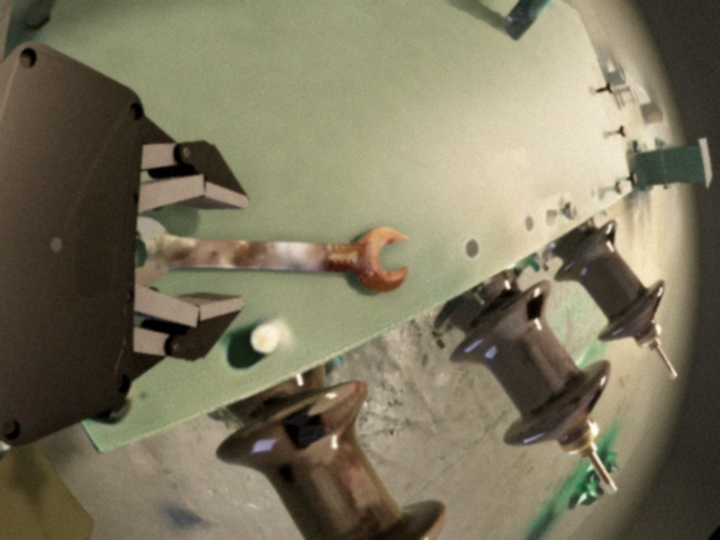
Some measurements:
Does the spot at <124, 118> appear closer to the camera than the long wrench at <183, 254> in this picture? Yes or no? yes
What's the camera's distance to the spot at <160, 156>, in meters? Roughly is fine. 0.10 m
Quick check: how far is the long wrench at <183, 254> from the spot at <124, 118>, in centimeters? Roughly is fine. 11 cm
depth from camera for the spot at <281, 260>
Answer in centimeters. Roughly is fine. 18 cm
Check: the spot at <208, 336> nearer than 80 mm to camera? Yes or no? no
